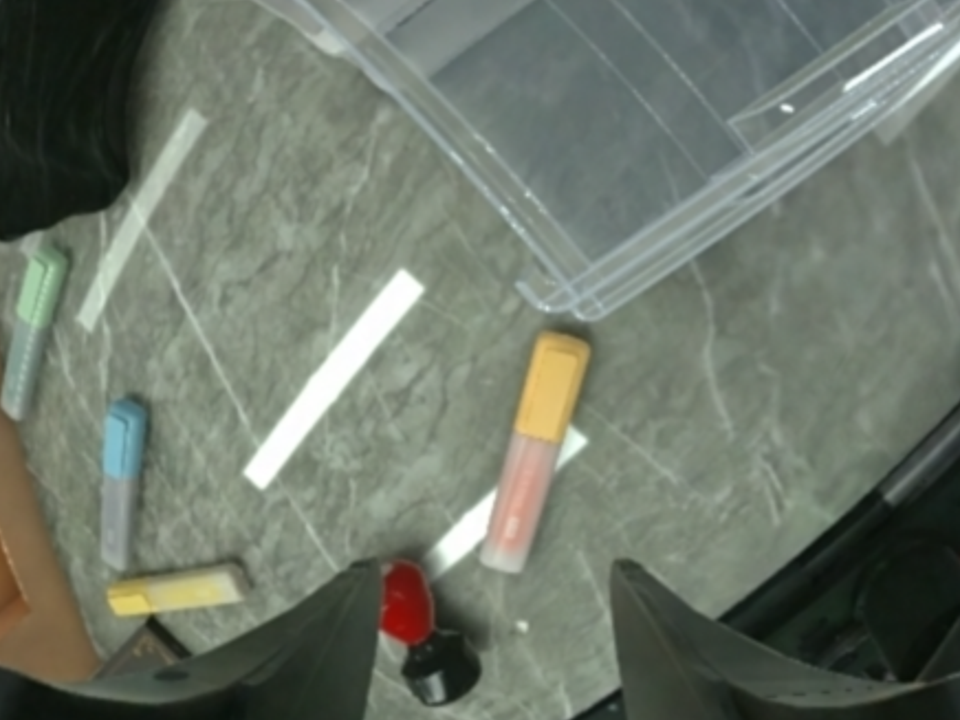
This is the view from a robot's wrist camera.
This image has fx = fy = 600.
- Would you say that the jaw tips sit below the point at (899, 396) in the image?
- Yes.
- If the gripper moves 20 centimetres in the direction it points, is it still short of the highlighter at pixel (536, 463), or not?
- No.
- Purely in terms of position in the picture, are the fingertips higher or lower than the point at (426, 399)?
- The fingertips are lower in the picture.
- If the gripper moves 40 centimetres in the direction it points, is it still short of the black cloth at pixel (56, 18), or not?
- No.
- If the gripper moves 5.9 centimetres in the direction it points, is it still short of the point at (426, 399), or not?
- Yes.
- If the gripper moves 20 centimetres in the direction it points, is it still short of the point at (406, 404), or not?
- No.
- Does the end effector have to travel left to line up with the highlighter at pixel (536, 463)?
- No.
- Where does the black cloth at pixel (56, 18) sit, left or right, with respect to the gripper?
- The black cloth at pixel (56, 18)? left.
